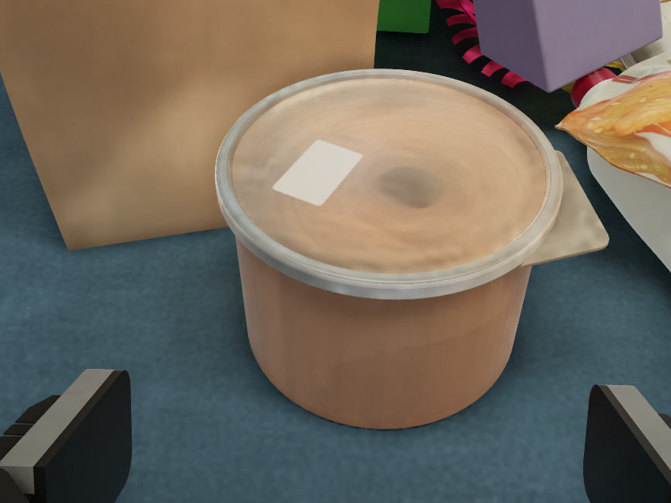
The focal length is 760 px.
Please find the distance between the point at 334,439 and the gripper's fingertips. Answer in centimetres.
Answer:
The point at 334,439 is 5.2 cm away.
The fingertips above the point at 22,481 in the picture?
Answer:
Yes.
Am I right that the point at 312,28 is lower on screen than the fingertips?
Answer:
No.
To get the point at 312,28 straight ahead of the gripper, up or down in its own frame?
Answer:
Move up.
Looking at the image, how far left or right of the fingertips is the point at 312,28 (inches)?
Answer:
It's 0.6 in left.
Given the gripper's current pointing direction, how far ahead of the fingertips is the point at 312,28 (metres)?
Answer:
0.082 m more.
